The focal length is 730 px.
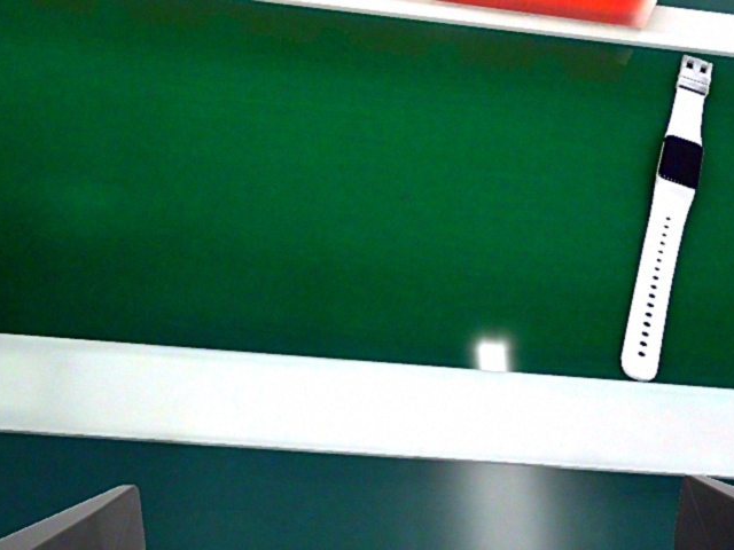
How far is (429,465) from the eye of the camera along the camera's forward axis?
310 mm

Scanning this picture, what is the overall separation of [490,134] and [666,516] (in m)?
0.235

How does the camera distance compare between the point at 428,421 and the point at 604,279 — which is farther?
the point at 604,279

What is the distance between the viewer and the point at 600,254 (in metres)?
0.392

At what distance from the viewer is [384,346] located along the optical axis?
0.343m

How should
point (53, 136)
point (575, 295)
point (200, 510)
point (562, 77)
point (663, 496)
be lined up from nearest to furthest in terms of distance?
point (200, 510) < point (663, 496) < point (575, 295) < point (53, 136) < point (562, 77)

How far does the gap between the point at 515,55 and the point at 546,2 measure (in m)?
0.051

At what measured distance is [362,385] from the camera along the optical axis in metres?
0.325

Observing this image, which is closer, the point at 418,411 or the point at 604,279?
the point at 418,411

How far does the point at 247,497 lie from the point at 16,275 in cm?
15.5

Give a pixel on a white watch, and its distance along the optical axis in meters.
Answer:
(641,345), 0.355 meters

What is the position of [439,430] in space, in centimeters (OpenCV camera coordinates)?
(3.2, 6.8, 31.7)

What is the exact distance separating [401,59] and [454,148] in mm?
84

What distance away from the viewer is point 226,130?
0.417 meters

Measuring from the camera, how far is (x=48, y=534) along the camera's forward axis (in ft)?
0.304

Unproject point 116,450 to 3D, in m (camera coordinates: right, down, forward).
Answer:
(-0.102, 0.072, 0.299)

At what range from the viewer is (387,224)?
388 mm

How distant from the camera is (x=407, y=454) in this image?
1.013 feet
